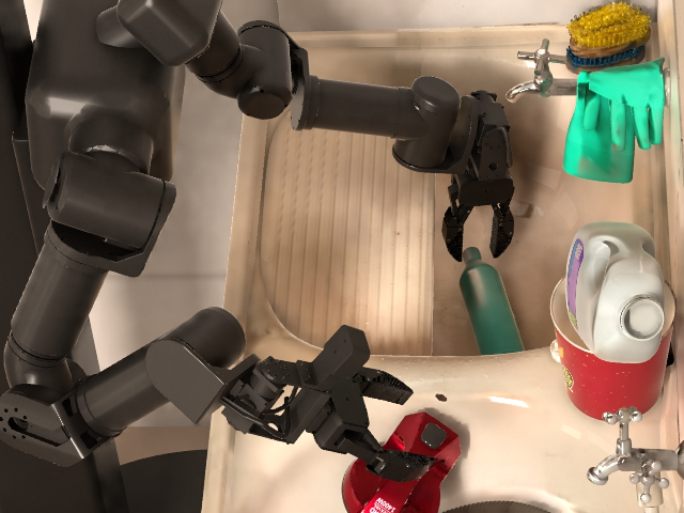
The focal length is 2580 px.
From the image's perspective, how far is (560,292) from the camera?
3333 millimetres

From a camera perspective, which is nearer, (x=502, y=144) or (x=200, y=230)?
(x=502, y=144)

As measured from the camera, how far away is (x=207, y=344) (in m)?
3.047

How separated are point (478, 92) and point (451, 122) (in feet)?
0.302

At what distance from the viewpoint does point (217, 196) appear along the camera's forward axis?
13.727 feet

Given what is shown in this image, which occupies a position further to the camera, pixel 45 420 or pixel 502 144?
pixel 502 144

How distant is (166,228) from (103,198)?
1.204 m

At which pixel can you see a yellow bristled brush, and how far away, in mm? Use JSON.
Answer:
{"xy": [588, 32], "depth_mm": 3782}

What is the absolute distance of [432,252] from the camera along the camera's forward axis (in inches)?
146.00

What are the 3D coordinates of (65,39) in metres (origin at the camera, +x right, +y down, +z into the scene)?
(-0.339, -0.267, 3.171)

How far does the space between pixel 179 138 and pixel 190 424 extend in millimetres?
724

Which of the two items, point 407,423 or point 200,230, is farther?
point 200,230

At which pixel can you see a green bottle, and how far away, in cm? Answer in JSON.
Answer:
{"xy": [506, 336], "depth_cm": 373.2}

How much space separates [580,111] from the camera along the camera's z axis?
3502mm

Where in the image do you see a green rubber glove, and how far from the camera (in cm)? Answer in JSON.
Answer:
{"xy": [589, 153], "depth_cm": 353.9}

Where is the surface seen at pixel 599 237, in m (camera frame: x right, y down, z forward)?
(0.320, -0.023, 3.215)

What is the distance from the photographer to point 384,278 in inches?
143.79

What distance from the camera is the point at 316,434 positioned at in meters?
3.125

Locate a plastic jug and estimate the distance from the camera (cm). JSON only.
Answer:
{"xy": [608, 316], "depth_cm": 308.0}

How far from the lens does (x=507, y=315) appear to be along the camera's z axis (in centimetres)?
376.7

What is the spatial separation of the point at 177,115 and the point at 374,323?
0.493 metres
